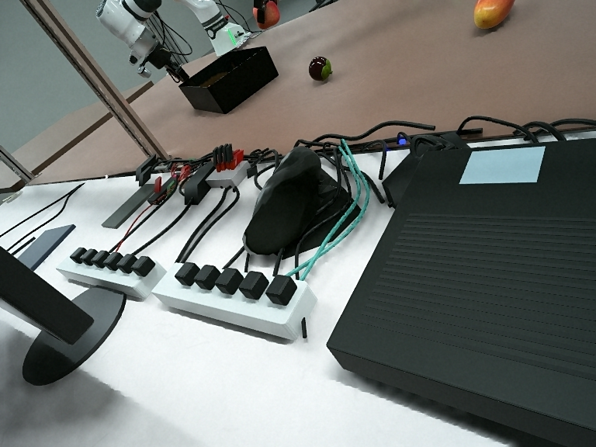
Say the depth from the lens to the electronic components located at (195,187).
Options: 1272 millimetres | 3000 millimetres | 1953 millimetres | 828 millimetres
828 millimetres

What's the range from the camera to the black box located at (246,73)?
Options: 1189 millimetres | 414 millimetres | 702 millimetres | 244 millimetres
1189 millimetres

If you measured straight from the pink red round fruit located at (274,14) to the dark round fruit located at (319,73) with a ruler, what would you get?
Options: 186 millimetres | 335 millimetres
335 millimetres

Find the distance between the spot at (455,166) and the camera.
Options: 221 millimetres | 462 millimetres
462 millimetres

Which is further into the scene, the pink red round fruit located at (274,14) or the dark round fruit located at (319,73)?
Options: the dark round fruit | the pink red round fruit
the pink red round fruit

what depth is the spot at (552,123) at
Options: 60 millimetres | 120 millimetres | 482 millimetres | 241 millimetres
482 millimetres

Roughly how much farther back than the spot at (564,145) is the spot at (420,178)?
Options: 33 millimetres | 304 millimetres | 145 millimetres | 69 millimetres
69 millimetres

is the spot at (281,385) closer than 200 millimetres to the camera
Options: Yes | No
No

